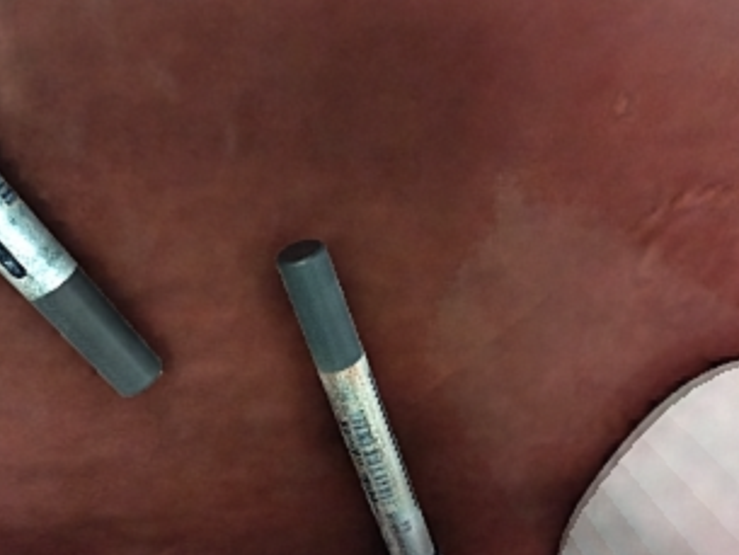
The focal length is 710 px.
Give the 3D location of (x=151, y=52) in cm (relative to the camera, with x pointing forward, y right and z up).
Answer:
(10.8, -3.1, 3.2)

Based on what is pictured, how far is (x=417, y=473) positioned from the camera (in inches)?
5.94

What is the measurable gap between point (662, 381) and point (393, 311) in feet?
0.220

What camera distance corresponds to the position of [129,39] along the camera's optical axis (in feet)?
0.350

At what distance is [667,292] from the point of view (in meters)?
0.146

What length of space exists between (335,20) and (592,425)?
0.332 ft

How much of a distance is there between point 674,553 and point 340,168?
9.6 centimetres

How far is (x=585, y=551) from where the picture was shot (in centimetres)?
15.2

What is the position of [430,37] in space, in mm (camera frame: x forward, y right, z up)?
(115, 10, 37)

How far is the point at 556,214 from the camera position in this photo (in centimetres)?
13.3

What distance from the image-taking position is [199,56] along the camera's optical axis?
109mm

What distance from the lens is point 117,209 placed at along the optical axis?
115 mm

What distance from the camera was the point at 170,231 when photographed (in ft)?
0.389
